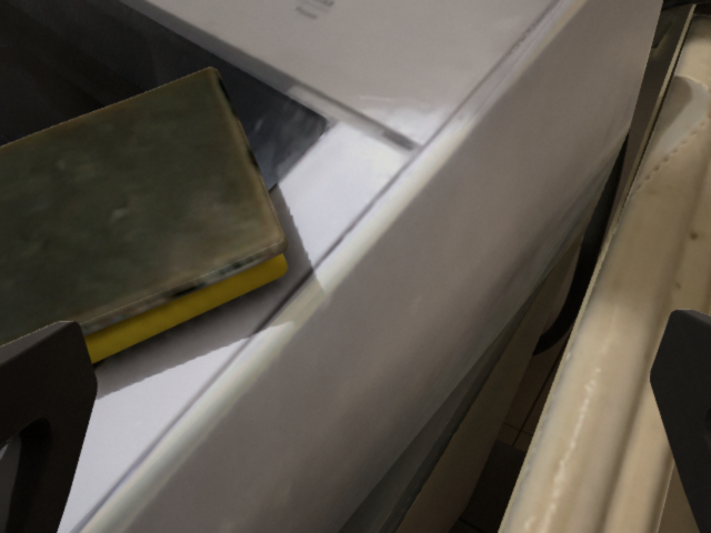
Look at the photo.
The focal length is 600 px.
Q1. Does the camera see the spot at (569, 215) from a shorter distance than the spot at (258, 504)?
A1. no

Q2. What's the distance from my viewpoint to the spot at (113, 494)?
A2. 0.164 m

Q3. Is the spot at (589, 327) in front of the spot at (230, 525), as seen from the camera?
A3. no

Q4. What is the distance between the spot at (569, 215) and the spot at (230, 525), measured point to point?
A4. 0.237 m

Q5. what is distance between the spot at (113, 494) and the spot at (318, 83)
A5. 0.152 m

